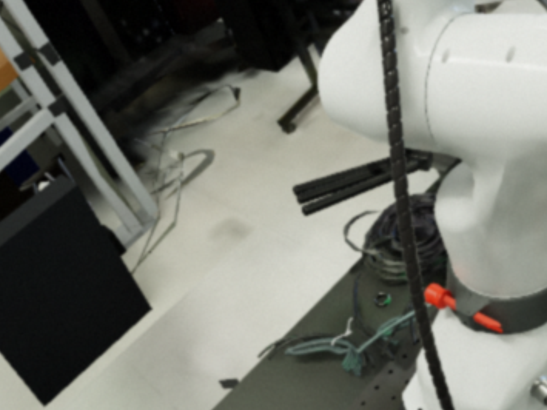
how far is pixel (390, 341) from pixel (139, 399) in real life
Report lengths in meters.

1.29

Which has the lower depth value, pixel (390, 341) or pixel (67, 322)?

pixel (390, 341)

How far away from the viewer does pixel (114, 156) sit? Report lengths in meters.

2.44

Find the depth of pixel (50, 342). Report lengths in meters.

2.10

